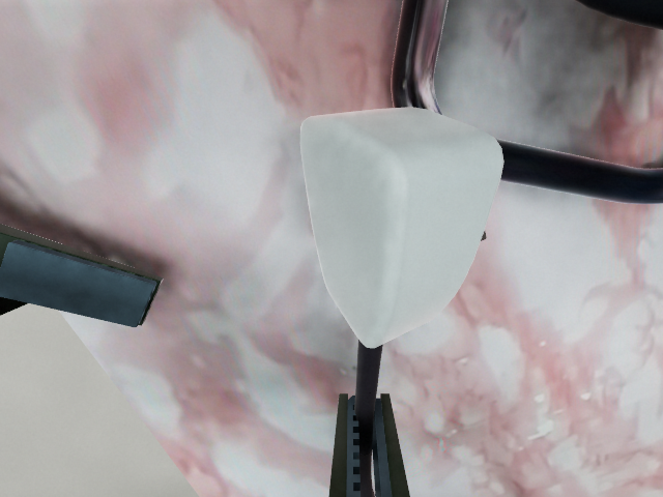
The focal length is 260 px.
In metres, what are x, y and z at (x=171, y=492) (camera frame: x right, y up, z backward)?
(-0.659, -1.035, -1.186)

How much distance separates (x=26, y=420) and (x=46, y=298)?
4.934 feet

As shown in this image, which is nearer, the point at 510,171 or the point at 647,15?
the point at 647,15

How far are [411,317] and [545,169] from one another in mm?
117

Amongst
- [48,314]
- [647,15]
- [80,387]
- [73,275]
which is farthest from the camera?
[80,387]

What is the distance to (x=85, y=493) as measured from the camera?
1172 millimetres

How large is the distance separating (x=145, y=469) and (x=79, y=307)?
4.914 feet

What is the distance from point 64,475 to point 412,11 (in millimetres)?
1792

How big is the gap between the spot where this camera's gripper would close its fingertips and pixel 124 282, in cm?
11.1

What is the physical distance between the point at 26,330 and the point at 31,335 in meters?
0.022

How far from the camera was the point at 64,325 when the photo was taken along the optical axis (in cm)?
96.8

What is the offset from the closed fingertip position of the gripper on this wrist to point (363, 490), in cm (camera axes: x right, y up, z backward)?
(0.1, -4.1, -1.2)

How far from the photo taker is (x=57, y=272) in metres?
0.109

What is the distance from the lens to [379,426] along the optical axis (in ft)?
0.301

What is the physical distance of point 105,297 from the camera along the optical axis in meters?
0.116

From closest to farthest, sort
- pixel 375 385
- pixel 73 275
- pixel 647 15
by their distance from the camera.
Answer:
pixel 647 15 < pixel 375 385 < pixel 73 275

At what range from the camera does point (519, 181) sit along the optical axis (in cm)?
11.9

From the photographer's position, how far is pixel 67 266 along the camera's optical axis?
0.109 m

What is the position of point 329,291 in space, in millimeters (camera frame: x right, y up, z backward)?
(1, -11, -70)

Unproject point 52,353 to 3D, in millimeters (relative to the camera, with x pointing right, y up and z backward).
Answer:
(-941, -360, -996)

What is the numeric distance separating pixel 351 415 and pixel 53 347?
4.352 ft

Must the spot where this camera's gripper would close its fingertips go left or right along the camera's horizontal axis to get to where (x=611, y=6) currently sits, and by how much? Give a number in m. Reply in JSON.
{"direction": "right", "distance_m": 0.024}

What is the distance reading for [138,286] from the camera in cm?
11.7

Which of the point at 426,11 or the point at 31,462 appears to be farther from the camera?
the point at 31,462

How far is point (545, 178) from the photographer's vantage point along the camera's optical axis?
11.5 cm

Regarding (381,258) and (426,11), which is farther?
(426,11)

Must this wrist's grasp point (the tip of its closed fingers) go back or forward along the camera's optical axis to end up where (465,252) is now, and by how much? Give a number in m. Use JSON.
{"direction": "back", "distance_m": 0.066}
